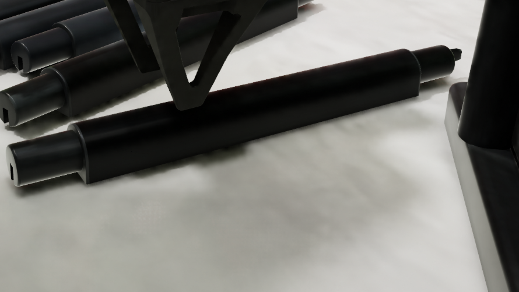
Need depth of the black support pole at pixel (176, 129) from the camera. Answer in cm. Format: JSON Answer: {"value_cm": 42.7}
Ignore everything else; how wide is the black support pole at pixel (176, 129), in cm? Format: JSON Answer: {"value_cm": 3.2}
